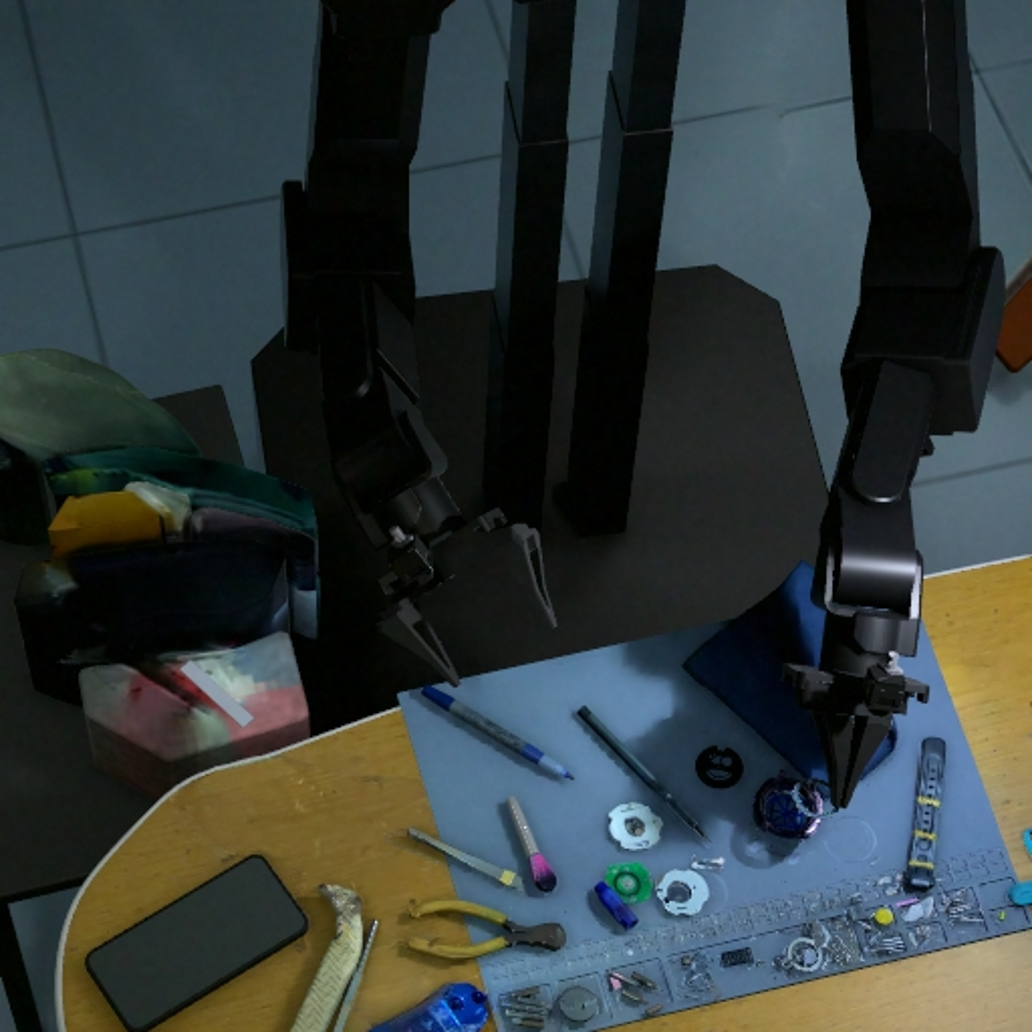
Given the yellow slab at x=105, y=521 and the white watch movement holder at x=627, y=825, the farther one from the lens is the yellow slab.
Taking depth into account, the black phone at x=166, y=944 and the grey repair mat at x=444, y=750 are 0.3 m apart.
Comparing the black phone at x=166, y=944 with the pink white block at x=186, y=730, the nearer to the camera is the black phone.
